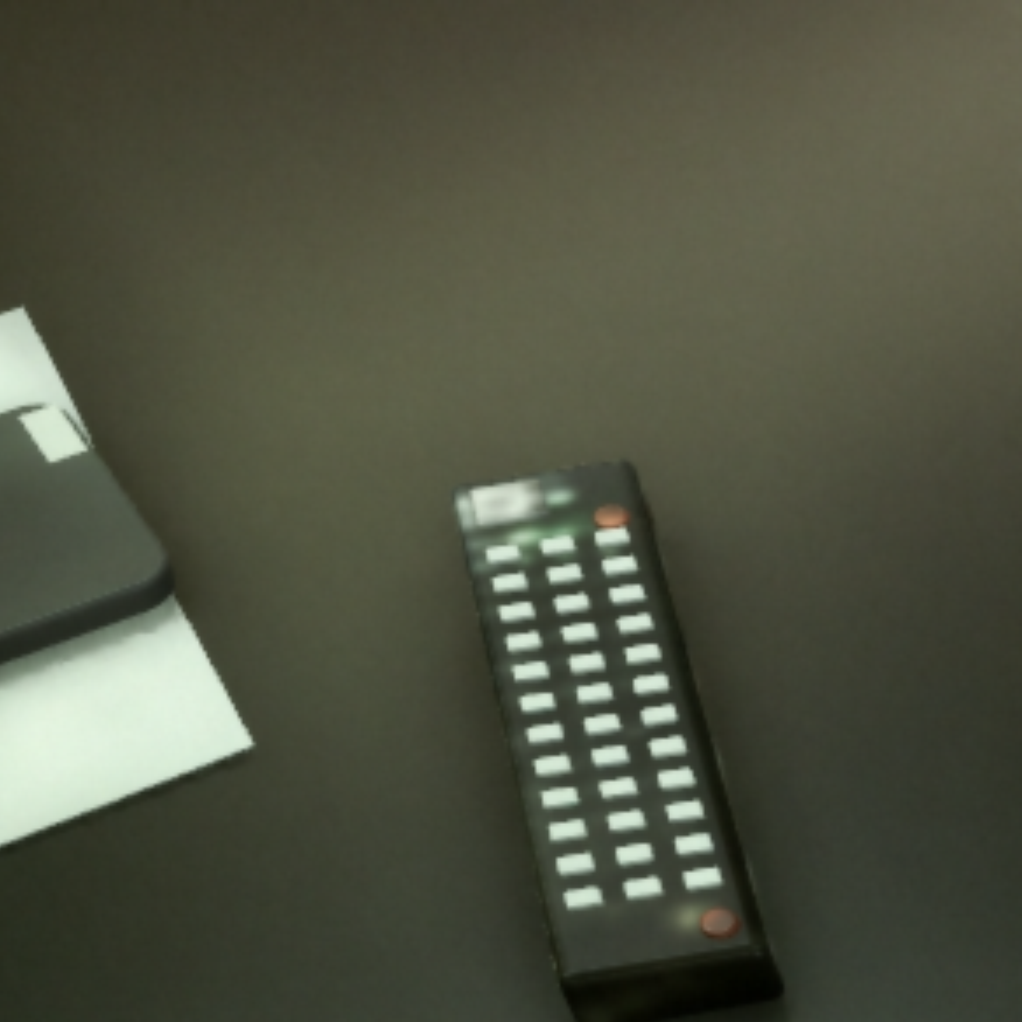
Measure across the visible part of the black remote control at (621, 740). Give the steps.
Real size ≈ 4.6 cm
Edge pixels: (511, 765), (709, 721)
Apparent size = √((709 - 511)² + (765 - 721)²) = 203 px
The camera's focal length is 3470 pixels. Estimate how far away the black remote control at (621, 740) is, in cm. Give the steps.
Distance from the camera = focal length × real size / apparent size = 3470 × 4.6 / 203 = 78.6 cm
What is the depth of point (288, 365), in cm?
91.9
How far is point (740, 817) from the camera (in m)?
0.79
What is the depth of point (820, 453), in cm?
87.6
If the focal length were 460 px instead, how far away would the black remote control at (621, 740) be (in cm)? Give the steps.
Distance from the camera = focal length × real size / apparent size = 460 × 4.6 / 203 = 10.4 cm
